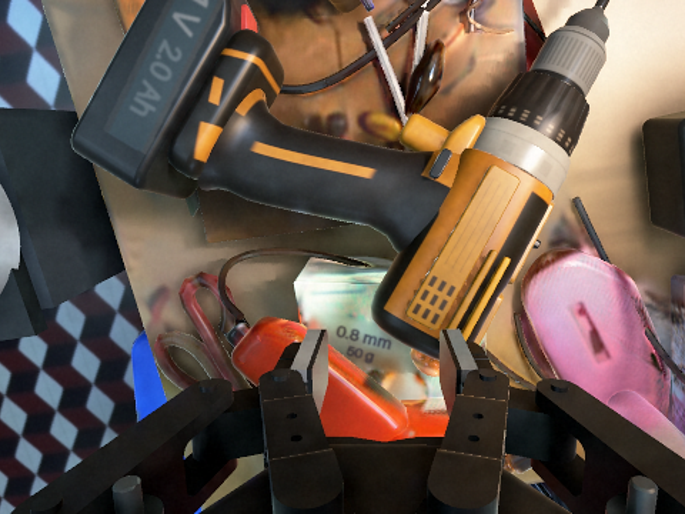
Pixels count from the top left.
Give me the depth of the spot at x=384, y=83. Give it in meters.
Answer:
0.282 m or so.
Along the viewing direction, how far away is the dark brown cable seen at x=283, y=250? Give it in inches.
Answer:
The depth is 12.2 in.
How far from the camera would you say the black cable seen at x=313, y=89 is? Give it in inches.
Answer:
Maybe 11.1 in.
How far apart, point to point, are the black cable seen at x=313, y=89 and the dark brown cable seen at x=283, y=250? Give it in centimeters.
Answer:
It's about 9.7 cm.
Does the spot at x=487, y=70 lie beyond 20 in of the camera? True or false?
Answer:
false
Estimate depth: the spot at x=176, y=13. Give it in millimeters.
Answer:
Maybe 219 mm.
